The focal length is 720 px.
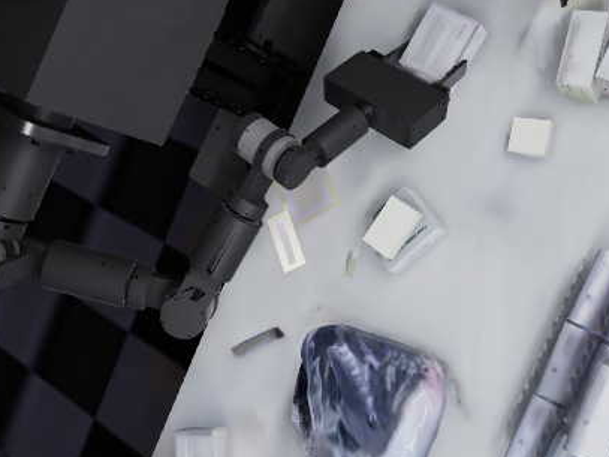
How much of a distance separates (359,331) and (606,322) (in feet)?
1.170

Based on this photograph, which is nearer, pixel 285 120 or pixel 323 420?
pixel 323 420

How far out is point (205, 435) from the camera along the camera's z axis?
1.174 metres

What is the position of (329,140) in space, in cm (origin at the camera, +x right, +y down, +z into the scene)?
(3.3, -11.4, 92.2)

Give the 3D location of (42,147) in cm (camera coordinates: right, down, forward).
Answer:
(-34.1, -10.5, 94.1)

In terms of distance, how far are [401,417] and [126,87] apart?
1.909 ft

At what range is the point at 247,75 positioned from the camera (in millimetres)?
1594

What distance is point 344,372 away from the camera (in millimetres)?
1029

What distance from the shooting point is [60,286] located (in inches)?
40.48

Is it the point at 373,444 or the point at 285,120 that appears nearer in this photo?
the point at 373,444

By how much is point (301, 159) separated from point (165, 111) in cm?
24.8

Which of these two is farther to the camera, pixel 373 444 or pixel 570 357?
pixel 373 444

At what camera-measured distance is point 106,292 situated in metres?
1.023

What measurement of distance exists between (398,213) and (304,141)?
0.614 feet

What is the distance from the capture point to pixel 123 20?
90.0 cm

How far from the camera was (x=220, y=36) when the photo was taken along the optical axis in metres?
1.418

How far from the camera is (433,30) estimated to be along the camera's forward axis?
1.041 metres
